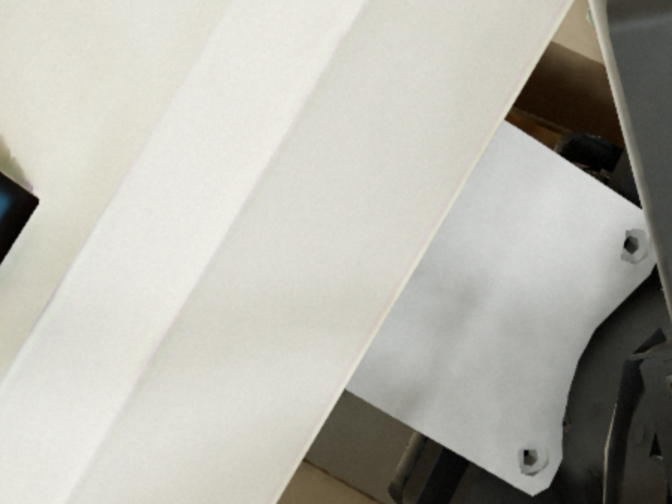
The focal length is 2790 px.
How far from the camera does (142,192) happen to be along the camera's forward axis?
15.24 inches

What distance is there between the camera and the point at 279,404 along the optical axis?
1.347 ft

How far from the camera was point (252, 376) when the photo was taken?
401 mm

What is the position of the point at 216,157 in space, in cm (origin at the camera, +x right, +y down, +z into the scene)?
(-1.6, -1.3, 38.5)

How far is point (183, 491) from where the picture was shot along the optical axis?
399 mm

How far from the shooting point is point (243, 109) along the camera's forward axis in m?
0.386

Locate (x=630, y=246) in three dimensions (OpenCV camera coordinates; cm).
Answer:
(5.1, -0.1, 47.9)

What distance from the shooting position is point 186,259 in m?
0.381

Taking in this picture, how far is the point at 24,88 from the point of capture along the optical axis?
0.438m

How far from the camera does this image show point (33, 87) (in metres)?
0.438

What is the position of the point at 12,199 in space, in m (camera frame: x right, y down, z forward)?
(-0.049, -0.008, 0.424)

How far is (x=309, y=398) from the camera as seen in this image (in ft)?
1.368
